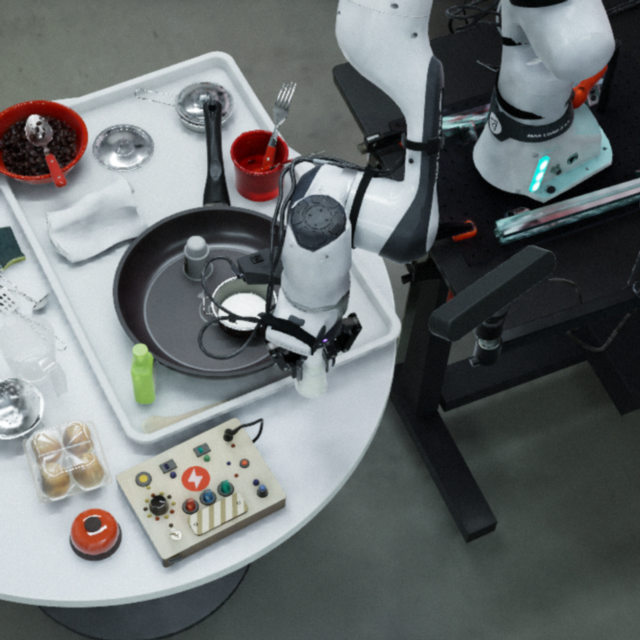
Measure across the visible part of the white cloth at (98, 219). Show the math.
True span ≈ 14.3 cm
Opposite edges: (53, 247), (133, 199)
Apparent span = √((133 − 53)² + (247 − 199)²) = 93 px
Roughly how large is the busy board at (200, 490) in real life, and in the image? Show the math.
True span ≈ 19.8 cm
Opposite edges: (137, 523), (263, 458)
Apparent span = √((263 − 137)² + (523 − 458)²) = 142 px
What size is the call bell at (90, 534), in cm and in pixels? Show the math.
True span ≈ 7.2 cm
Opposite edges: (69, 534), (122, 534)
Apparent span = 122 − 69 = 53 px
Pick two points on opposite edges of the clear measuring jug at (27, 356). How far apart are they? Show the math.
True span ≈ 7.1 cm
Opposite edges: (6, 361), (56, 350)
Apparent span = √((56 − 6)² + (361 − 350)²) = 51 px
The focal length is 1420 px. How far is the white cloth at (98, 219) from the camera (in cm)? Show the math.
Depth = focal length × true span ÷ apparent span = 1420 × 14.3 ÷ 93 = 218.3 cm
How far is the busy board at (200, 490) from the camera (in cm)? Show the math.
Depth = focal length × true span ÷ apparent span = 1420 × 19.8 ÷ 142 = 198.0 cm
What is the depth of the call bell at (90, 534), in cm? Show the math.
Depth = focal length × true span ÷ apparent span = 1420 × 7.2 ÷ 53 = 192.9 cm
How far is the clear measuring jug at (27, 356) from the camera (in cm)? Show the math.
Depth = focal length × true span ÷ apparent span = 1420 × 7.1 ÷ 51 = 197.7 cm
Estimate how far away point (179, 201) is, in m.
2.286
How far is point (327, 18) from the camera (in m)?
3.540
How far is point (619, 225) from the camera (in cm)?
225.7
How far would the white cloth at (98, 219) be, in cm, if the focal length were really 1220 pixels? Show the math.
Depth = focal length × true span ÷ apparent span = 1220 × 14.3 ÷ 93 = 187.6 cm
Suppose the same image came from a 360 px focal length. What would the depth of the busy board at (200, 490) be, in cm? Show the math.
Depth = focal length × true span ÷ apparent span = 360 × 19.8 ÷ 142 = 50.2 cm
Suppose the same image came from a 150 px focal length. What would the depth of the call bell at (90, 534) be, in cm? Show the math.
Depth = focal length × true span ÷ apparent span = 150 × 7.2 ÷ 53 = 20.4 cm
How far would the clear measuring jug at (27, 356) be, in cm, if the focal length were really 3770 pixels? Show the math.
Depth = focal length × true span ÷ apparent span = 3770 × 7.1 ÷ 51 = 524.8 cm
